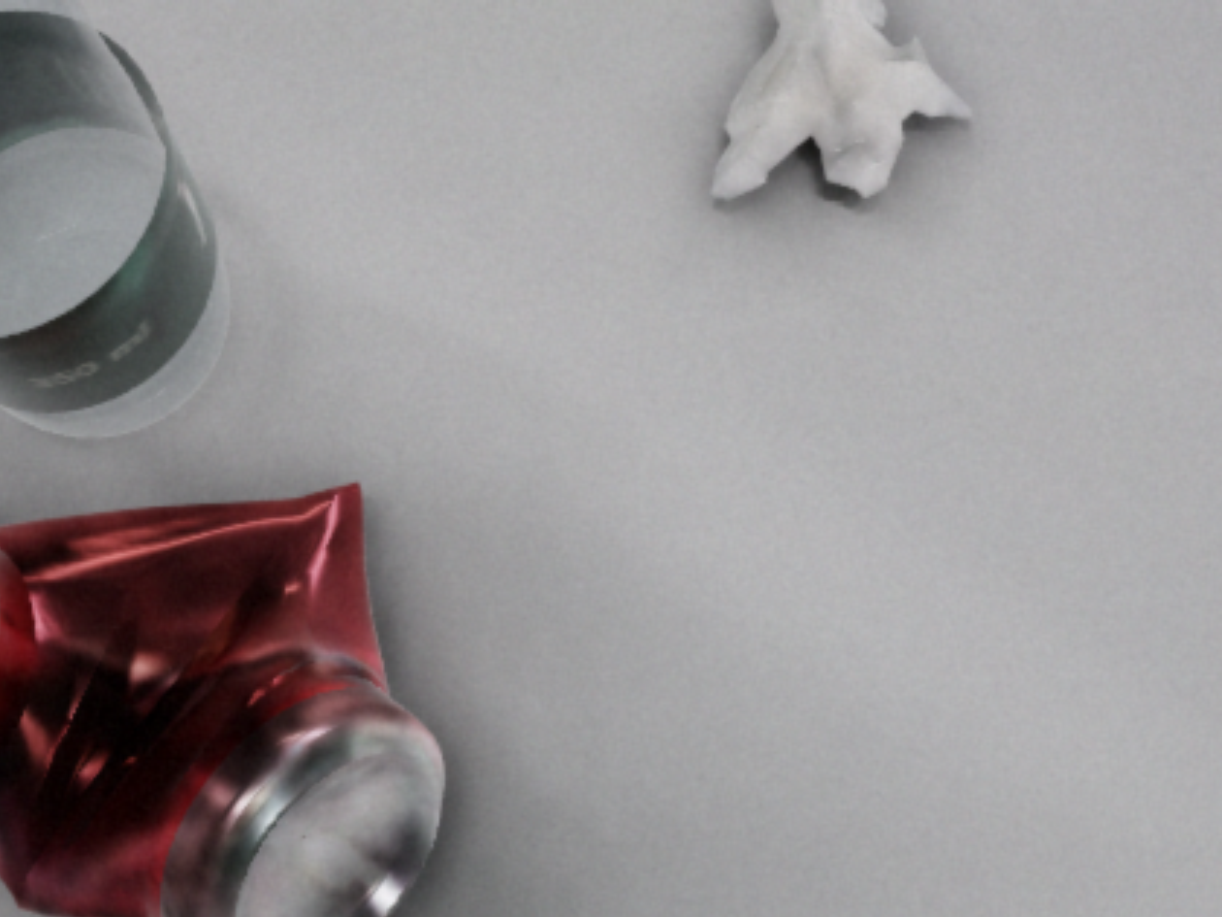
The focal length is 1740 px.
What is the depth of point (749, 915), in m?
0.330
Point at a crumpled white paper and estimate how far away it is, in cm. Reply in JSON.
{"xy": [853, 135], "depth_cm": 34.0}
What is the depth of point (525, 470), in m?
0.348
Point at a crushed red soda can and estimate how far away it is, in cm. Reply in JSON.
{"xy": [199, 662], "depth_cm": 31.4}
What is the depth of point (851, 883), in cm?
33.1
